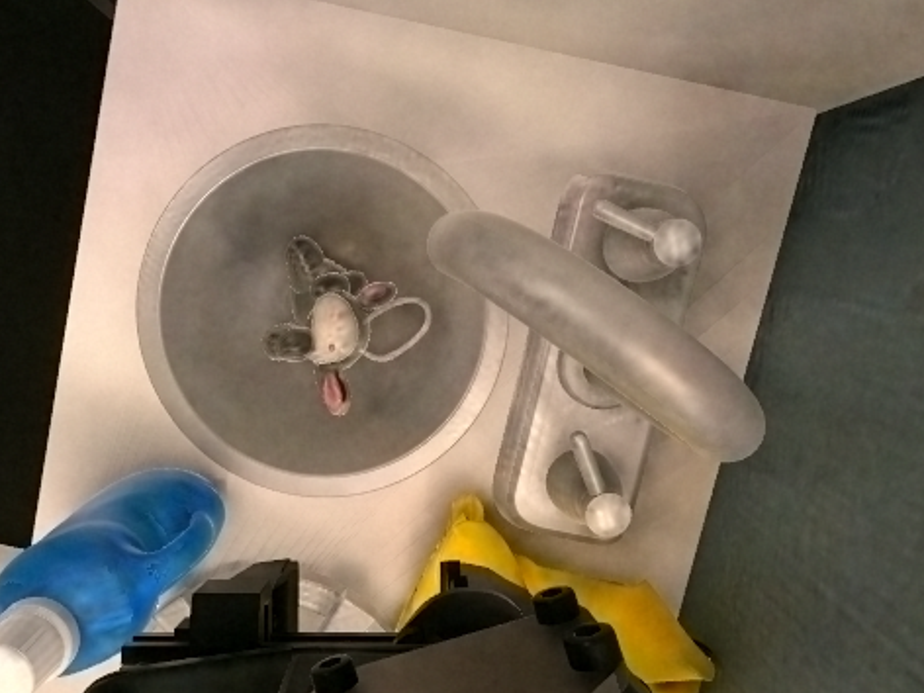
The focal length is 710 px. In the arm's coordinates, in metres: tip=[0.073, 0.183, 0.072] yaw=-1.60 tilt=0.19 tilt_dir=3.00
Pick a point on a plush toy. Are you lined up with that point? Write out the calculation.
Plush toy: pixel (329, 304)
Where the gripper would land: (381, 467)
Error right in the image ~ -0.023 m
Error up in the image ~ 0.072 m
Image right, in the arm's axes = (cos(yaw), sin(yaw)) = (cos(-1.60), sin(-1.60)) = (-0.029, -1.000)
Image up, in the arm's axes = (-sin(yaw), cos(yaw)) = (1.000, -0.029)
Move = error right * image right + error up * image up = -0.023 * (-0.029, -1.000) + 0.072 * (1.000, -0.029) = (0.073, 0.021) m
Goal = tip + move = (0.073, 0.183) + (0.073, 0.021) = (0.146, 0.204) m
Length of the move = sqrt(0.073**2 + 0.021**2) = 0.076 m
Lined up (within 0.02 m)? 0.076 >= 0.02, so no
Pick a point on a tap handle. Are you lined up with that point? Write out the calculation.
Tap handle: pixel (600, 488)
Where the gripper would land: (381, 467)
Error right in the image ~ 0.080 m
Error up in the image ~ 0.009 m, ignoring height (the point only appears below the landing spot because of the viewpoint)
Image right, in the arm's axes = (cos(yaw), sin(yaw)) = (cos(-1.60), sin(-1.60)) = (-0.029, -1.000)
Image up, in the arm's axes = (-sin(yaw), cos(yaw)) = (1.000, -0.029)
Move = error right * image right + error up * image up = 0.080 * (-0.029, -1.000) + 0.009 * (1.000, -0.029) = (0.007, -0.080) m
Goal = tip + move = (0.073, 0.183) + (0.007, -0.080) = (0.080, 0.103) m
Length of the move = sqrt(0.007**2 + (-0.080)**2) = 0.080 m
Lined up (within 0.02 m)? 0.080 >= 0.02, so no
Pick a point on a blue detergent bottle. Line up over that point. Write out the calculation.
Blue detergent bottle: pixel (106, 537)
Where the gripper would land: (381, 467)
Error right in the image ~ -0.091 m
Error up in the image ~ -0.001 m
Image right, in the arm's axes = (cos(yaw), sin(yaw)) = (cos(-1.60), sin(-1.60)) = (-0.029, -1.000)
Image up, in the arm's axes = (-sin(yaw), cos(yaw)) = (1.000, -0.029)
Move = error right * image right + error up * image up = -0.091 * (-0.029, -1.000) + (-0.001) * (1.000, -0.029) = (0.002, 0.091) m
Goal = tip + move = (0.073, 0.183) + (0.002, 0.091) = (0.075, 0.274) m
Length of the move = sqrt(0.002**2 + 0.091**2) = 0.091 m
Lined up before the move (within 0.02 m)? 0.091 >= 0.02, so no
